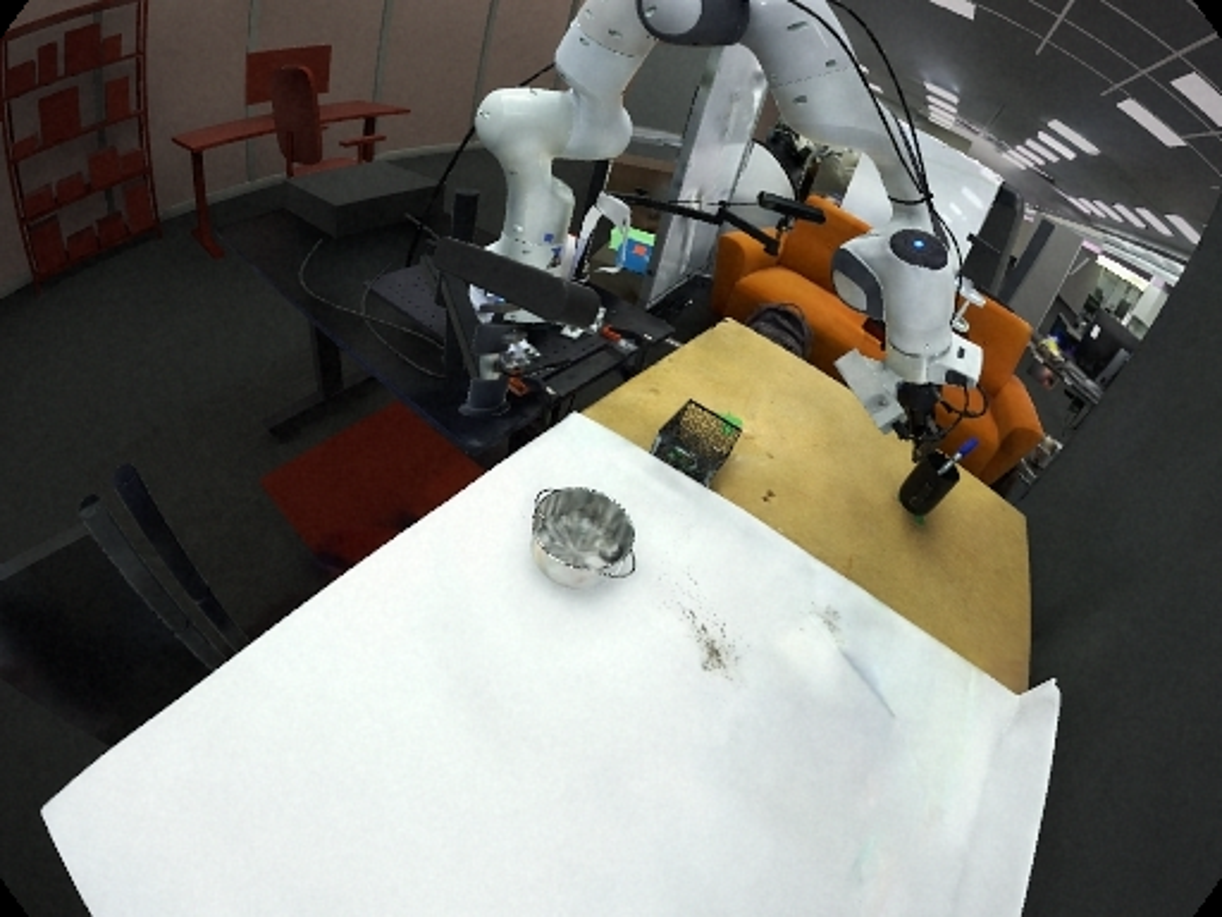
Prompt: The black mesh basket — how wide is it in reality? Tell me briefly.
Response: It's about 11.2 cm across.

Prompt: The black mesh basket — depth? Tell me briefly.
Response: I'd say 83.6 cm.

